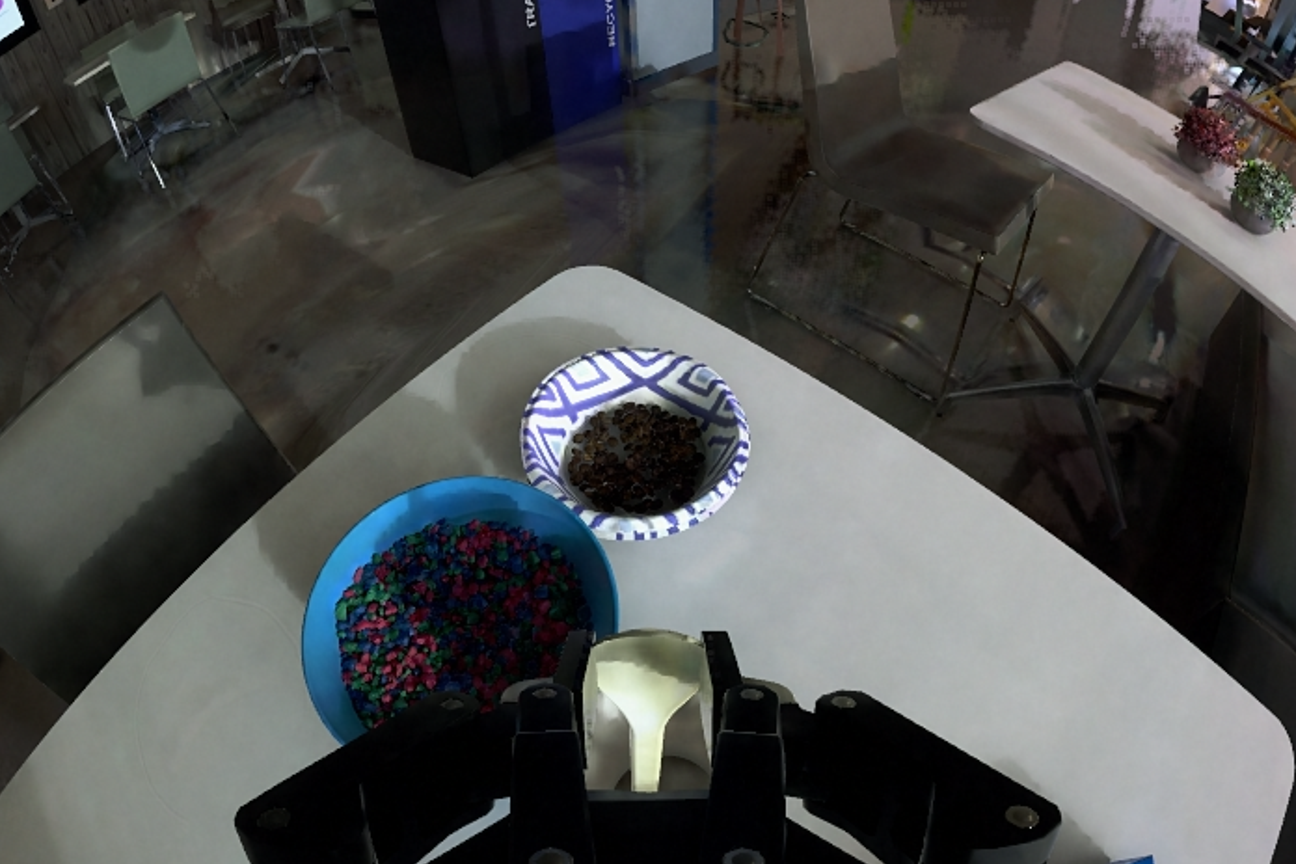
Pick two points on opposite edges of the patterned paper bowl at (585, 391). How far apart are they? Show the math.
True size ≈ 14.4 cm
Edges: (521, 440), (748, 440)
Size in pixels = 748 - 521 = 227 px
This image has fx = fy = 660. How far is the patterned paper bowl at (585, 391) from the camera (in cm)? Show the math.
Distance from the camera = focal length · true size / size in pixels = 660 · 14.4 / 227 = 41.9 cm
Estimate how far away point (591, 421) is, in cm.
45.5
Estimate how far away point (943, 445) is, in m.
1.386
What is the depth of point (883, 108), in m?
1.328
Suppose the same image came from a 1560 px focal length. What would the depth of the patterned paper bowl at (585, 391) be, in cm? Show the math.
Distance from the camera = focal length · true size / size in pixels = 1560 · 14.4 / 227 = 99.0 cm
